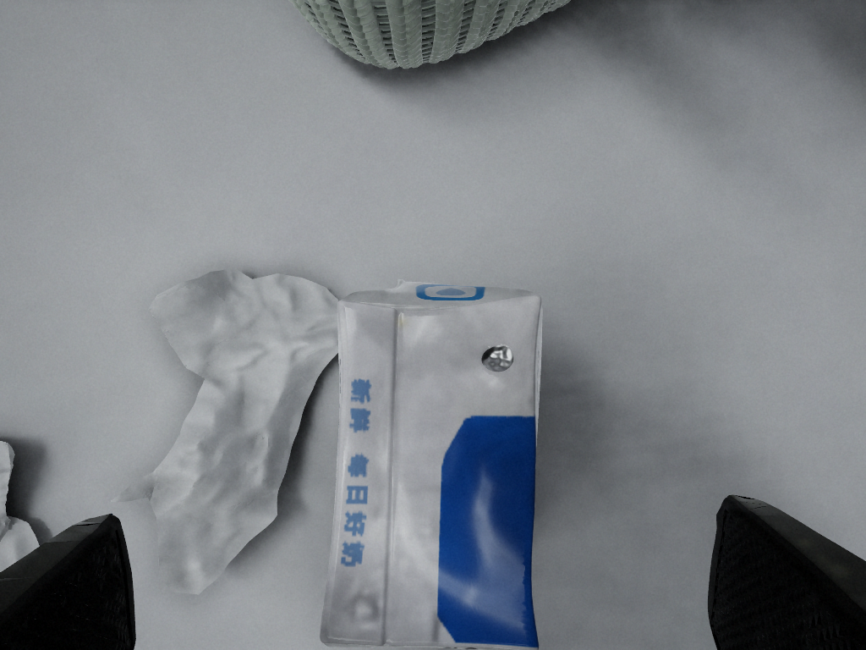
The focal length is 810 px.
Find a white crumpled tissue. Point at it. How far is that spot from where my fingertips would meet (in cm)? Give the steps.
Where the fingertips would meet: pixel (425, 551), depth ~ 12.5 cm
White crumpled tissue: pixel (236, 434), depth ~ 22.9 cm
Forward = object depth - fingertip depth = 22.9 - 12.5 = 10.4 cm
Right of the fingertips ~ -5.4 cm
Down from the fingertips ~ -0.4 cm
Total distance = sqrt(forward**2 + right**2 + down**2) = sqrt(10.4**2 + (-5.4)**2 + (-0.4)**2) = 11.7 cm
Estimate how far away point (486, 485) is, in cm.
14.7
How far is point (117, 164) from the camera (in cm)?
26.5
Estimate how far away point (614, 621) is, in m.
0.246
